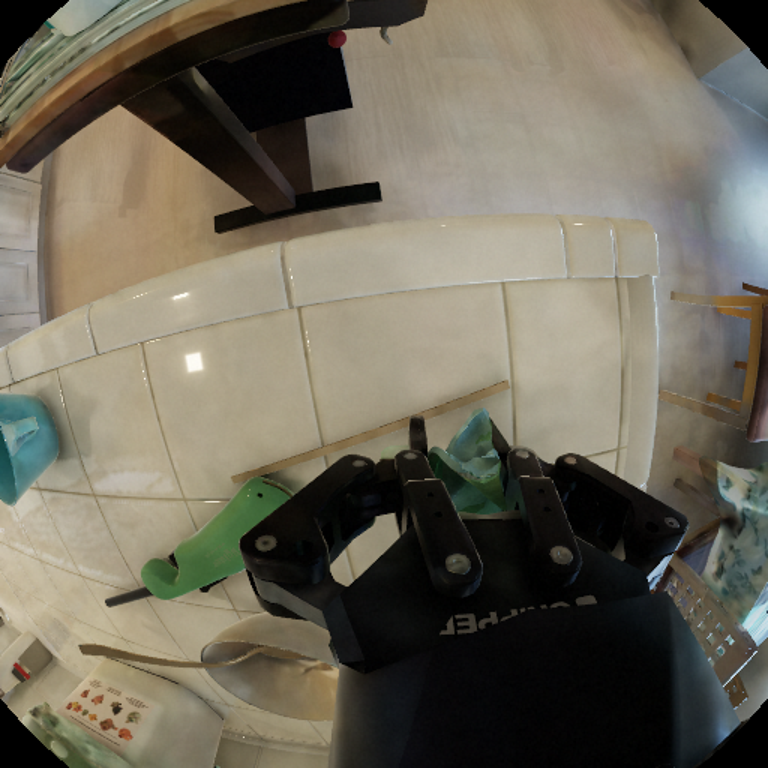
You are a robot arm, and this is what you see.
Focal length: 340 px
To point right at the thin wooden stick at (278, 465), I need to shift 9.7 centimeters left and 3.0 centimeters down.
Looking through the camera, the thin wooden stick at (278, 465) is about 19.4 centimeters away.
